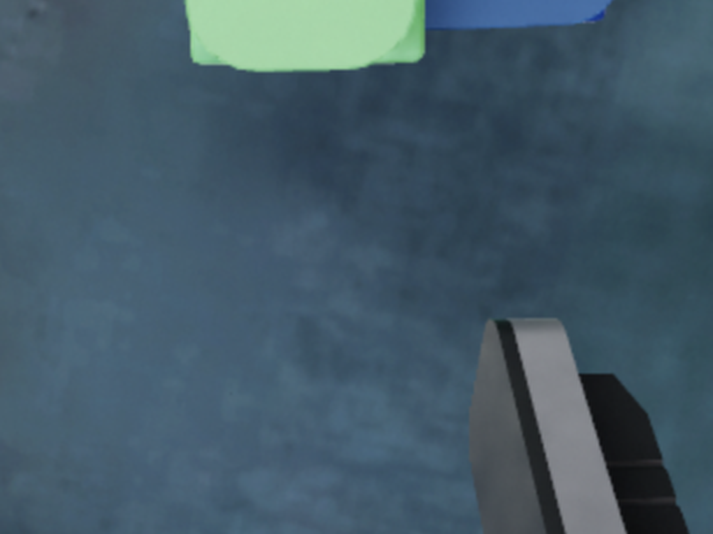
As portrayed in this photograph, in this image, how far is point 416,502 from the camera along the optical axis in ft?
0.873

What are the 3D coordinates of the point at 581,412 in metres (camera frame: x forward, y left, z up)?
(0.109, -0.020, -0.013)

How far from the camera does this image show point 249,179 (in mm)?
241

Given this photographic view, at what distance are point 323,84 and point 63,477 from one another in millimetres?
108

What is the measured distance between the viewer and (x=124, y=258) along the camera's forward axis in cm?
24.6

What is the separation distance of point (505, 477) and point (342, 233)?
0.135 metres

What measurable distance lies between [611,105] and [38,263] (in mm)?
125

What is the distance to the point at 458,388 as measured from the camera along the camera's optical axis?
10.13 inches

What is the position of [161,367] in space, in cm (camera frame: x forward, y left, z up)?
(25.4, 4.3, -2.2)

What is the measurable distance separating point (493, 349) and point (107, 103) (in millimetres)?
140

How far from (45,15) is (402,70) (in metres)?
0.074

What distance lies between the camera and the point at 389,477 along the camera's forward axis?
0.865 ft

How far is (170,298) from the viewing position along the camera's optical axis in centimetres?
24.9

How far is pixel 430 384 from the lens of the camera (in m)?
0.257

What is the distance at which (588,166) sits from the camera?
24.2 centimetres

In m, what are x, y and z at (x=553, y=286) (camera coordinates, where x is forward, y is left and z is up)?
(0.250, -0.041, -0.004)

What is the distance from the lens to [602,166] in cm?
24.2
